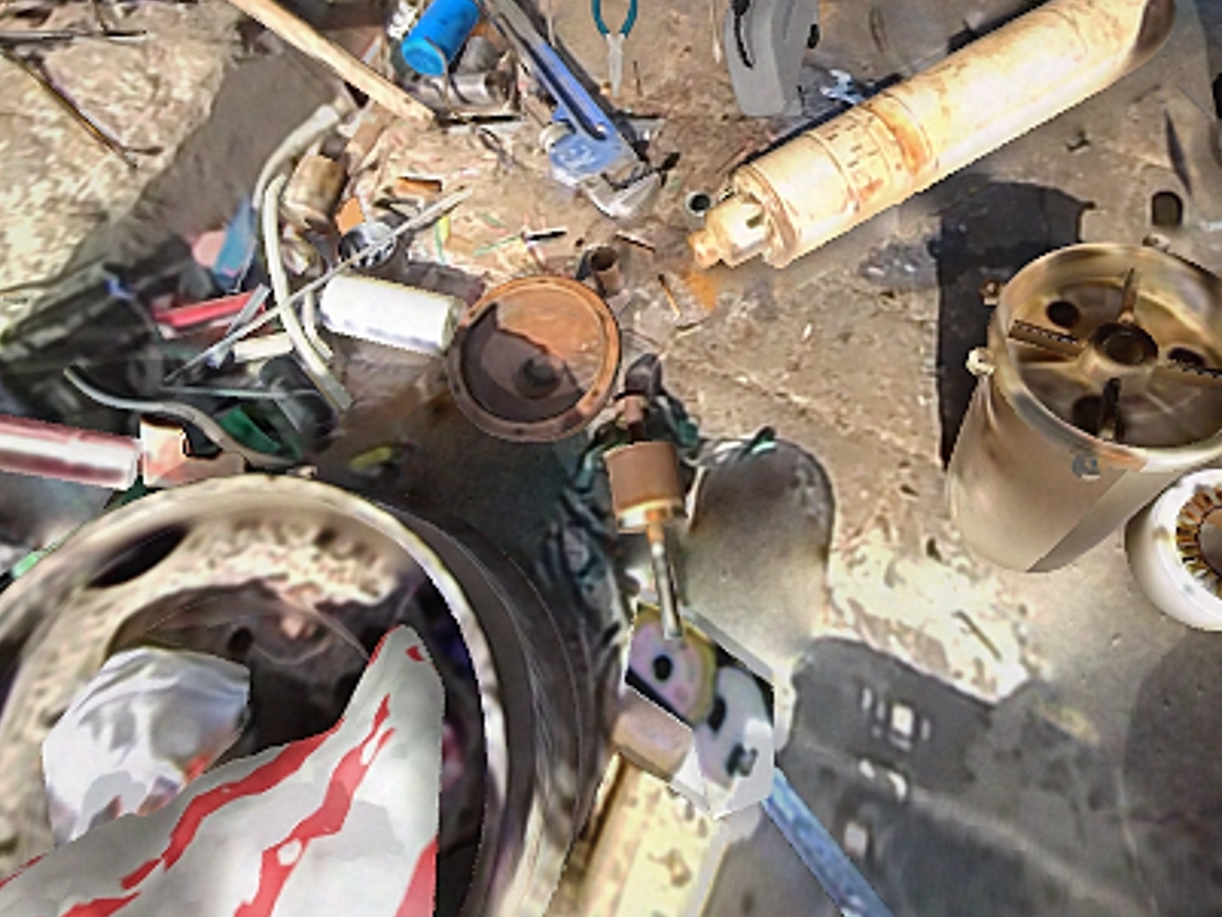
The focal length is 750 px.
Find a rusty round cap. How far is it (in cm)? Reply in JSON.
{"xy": [522, 351], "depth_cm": 69.6}
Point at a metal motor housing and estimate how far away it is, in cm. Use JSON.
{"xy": [1141, 376], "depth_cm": 41.6}
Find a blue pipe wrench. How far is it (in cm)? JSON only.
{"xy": [586, 156], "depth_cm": 76.9}
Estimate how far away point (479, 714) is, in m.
0.49
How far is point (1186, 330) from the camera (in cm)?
44.3
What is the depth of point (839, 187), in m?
0.65
